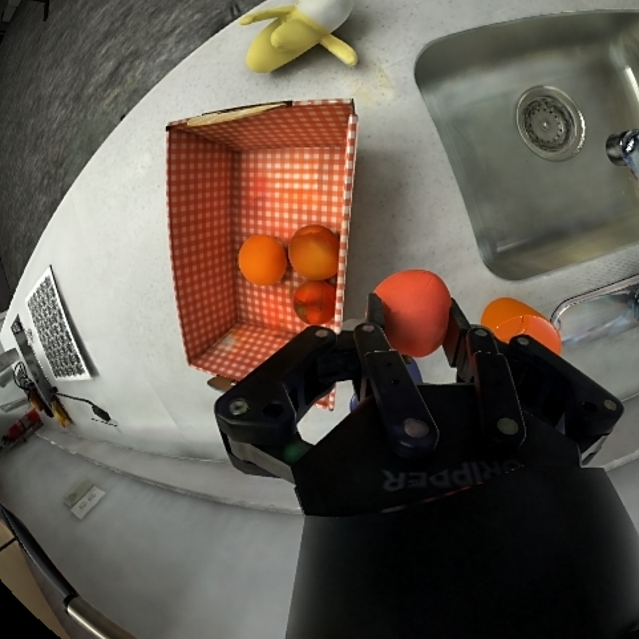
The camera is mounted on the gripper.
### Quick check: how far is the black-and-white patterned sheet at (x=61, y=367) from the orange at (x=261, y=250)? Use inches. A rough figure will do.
approximately 35 in

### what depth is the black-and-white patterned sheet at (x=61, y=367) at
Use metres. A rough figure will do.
approximately 0.74 m

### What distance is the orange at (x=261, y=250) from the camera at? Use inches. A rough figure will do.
approximately 12 in

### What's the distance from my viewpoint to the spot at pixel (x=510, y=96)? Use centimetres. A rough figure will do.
approximately 29 cm

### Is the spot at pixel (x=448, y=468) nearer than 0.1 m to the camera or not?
yep

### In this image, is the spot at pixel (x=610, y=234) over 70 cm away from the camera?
nope

